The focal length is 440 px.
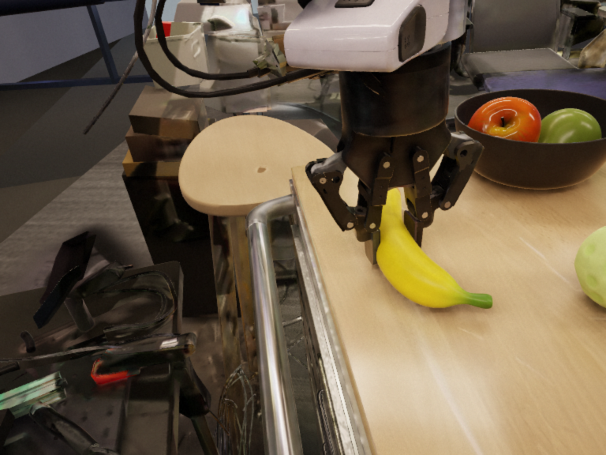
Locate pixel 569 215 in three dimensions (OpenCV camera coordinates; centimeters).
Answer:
(25.9, -1.2, 42.7)

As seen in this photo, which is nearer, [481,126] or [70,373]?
[481,126]

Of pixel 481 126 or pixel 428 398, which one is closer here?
pixel 428 398

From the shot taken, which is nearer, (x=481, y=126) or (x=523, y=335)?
(x=523, y=335)

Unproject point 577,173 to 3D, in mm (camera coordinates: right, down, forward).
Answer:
(273, -54, 436)

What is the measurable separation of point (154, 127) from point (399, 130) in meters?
0.967

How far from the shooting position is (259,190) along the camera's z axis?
74.6 centimetres

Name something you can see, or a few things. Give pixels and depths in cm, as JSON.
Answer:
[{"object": "yellow banana", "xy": [429, 277], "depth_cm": 32.9}]

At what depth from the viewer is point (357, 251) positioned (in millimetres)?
412

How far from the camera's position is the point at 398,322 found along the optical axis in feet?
1.094

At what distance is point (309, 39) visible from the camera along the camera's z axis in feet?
0.746

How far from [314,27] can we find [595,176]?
16.06 inches

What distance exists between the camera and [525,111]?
0.448 meters

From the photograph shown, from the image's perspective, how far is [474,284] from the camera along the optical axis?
0.360 meters

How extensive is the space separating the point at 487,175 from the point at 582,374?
0.250m

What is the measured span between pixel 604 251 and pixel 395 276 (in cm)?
14.3

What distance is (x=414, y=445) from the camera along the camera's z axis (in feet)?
0.834

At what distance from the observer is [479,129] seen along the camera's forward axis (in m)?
0.463
